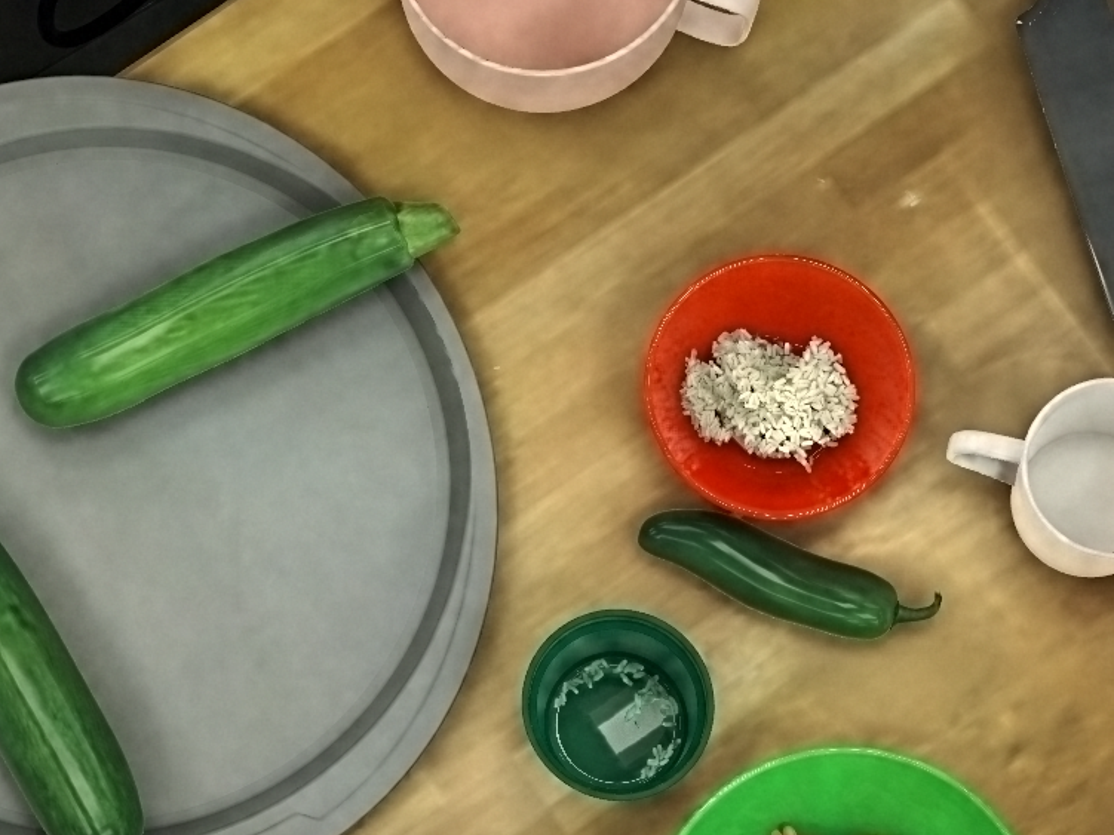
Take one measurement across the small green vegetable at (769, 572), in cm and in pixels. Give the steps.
True size ~ 11.5 cm
Edge pixels: (641, 526), (907, 622)
Apparent size = sqrt((907 - 641)**2 + (622 - 526)**2) = 283 px
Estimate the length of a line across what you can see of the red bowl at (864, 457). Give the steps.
True size ~ 10.9 cm
Edge pixels: (644, 387), (914, 387)
Apparent size = 914 - 644 = 270 px
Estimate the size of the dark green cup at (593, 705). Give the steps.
True size ~ 7.5 cm
Edge pixels: (522, 705), (714, 705)
Apparent size = 714 - 522 = 192 px
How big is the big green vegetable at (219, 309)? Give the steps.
True size ~ 19.1 cm
Edge pixels: (20, 406), (437, 203)
Apparent size = sqrt((437 - 20)**2 + (406 - 203)**2) = 464 px
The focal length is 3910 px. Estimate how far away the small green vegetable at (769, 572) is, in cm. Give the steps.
Distance = focal length * true size / apparent size = 3910 * 11.5 / 283 = 158.9 cm
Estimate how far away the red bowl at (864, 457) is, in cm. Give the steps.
Distance = focal length * true size / apparent size = 3910 * 10.9 / 270 = 157.8 cm
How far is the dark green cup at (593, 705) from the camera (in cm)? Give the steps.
Distance = focal length * true size / apparent size = 3910 * 7.5 / 192 = 152.7 cm
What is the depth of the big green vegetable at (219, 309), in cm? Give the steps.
Distance = focal length * true size / apparent size = 3910 * 19.1 / 464 = 161.0 cm
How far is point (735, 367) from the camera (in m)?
1.621
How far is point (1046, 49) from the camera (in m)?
1.633
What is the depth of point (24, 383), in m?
1.614
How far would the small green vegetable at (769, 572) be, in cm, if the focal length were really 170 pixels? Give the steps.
Distance = focal length * true size / apparent size = 170 * 11.5 / 283 = 6.9 cm
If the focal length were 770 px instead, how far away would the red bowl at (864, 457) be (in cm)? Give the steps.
Distance = focal length * true size / apparent size = 770 * 10.9 / 270 = 31.1 cm
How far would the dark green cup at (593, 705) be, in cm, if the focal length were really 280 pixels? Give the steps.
Distance = focal length * true size / apparent size = 280 * 7.5 / 192 = 10.9 cm
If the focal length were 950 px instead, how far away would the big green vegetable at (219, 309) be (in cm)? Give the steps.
Distance = focal length * true size / apparent size = 950 * 19.1 / 464 = 39.1 cm
